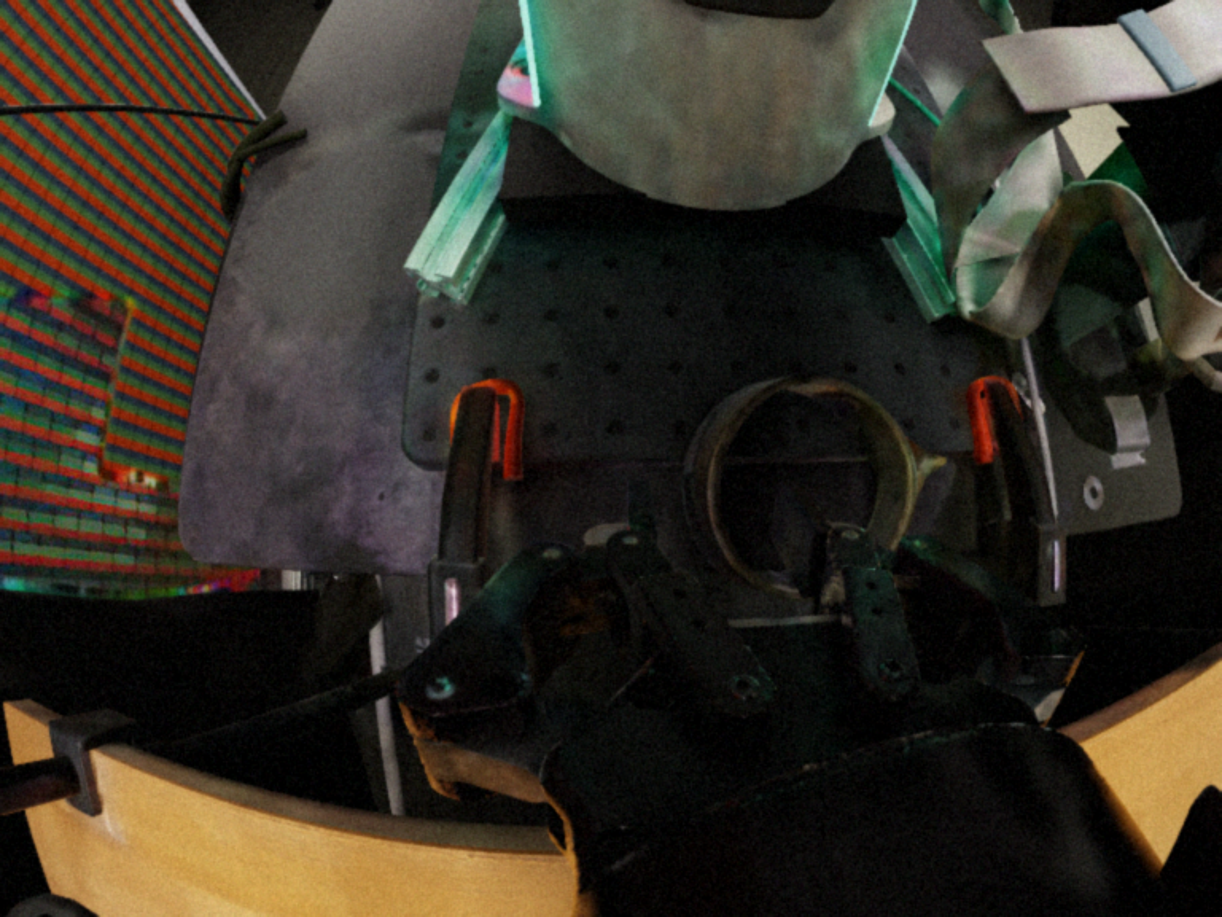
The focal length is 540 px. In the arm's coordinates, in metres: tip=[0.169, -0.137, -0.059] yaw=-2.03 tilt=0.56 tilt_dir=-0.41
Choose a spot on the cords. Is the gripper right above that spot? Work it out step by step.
Cords: at (236, 169)
Going straight down, the gripper lands at: (704, 512)
Gap right in the image ≈ -0.276 m
Gap up in the image ≈ 0.214 m
Image right, in the arm's axes = (cos(yaw), sin(yaw)) = (cos(-2.03), sin(-2.03)) = (-0.443, -0.896)
Image up, in the arm's axes = (-sin(yaw), cos(yaw)) = (0.896, -0.443)
Move = gap right × image right + gap up × image up = -0.276 × (-0.443, -0.896) + 0.214 × (0.896, -0.443) = (0.314, 0.152) m
New position = tip + move = (0.169, -0.137) + (0.314, 0.152) = (0.483, 0.015) m
Length of the move = √(0.314² + 0.152²) = 0.349 m
Lined up (within 0.02 m)? 0.349 ≥ 0.02, so no
